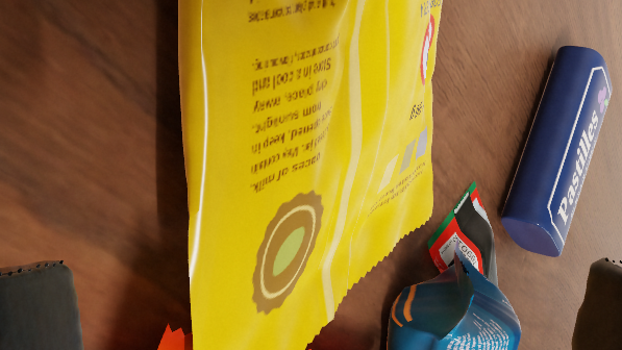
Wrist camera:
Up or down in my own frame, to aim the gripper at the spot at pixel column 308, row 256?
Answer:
Down
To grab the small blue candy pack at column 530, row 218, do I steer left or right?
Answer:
Right
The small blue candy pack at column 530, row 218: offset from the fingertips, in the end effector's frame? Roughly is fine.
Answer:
Right 3 in; down 3 in; forward 8 in
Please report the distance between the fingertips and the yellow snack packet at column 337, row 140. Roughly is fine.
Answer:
3 in
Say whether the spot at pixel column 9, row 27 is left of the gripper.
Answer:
Yes
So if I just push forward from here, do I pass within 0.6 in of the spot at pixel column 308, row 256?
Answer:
No
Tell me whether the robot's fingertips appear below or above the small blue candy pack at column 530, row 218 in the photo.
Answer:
Below
